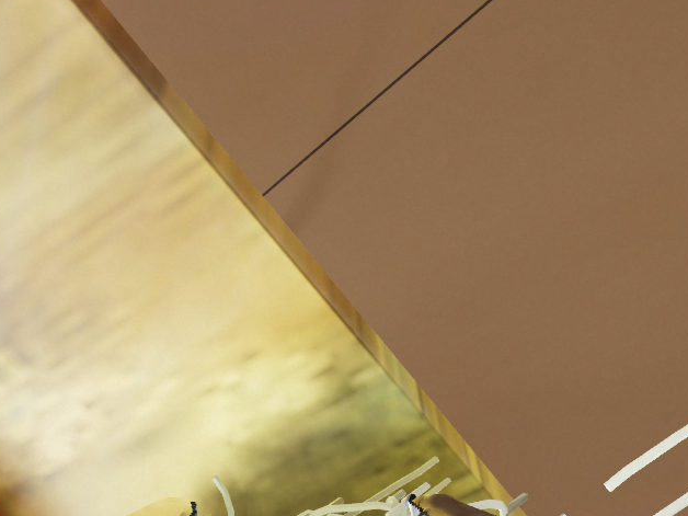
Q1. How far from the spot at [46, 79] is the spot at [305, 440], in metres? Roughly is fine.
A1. 0.12 metres.

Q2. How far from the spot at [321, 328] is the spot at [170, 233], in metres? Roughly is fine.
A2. 0.05 metres.

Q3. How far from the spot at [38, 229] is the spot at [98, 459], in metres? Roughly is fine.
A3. 0.08 metres.

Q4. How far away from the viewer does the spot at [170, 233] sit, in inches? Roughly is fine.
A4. 9 inches.

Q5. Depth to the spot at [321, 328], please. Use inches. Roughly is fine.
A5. 10 inches.

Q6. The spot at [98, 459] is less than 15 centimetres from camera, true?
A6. No.

